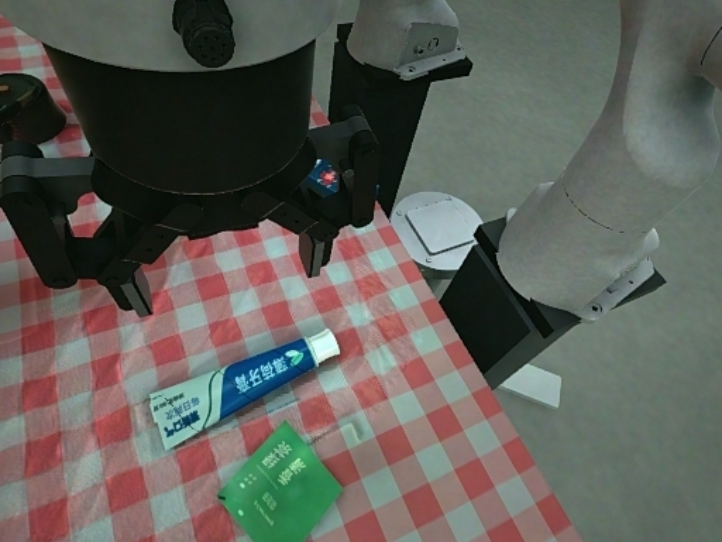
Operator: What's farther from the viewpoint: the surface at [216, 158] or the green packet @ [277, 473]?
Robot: the green packet @ [277, 473]
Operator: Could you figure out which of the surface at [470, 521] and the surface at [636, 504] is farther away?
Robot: the surface at [636, 504]
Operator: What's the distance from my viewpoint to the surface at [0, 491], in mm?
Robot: 387 mm
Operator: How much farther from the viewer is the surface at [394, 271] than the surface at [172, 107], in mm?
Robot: 461 mm
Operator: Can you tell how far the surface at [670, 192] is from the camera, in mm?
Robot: 395 mm
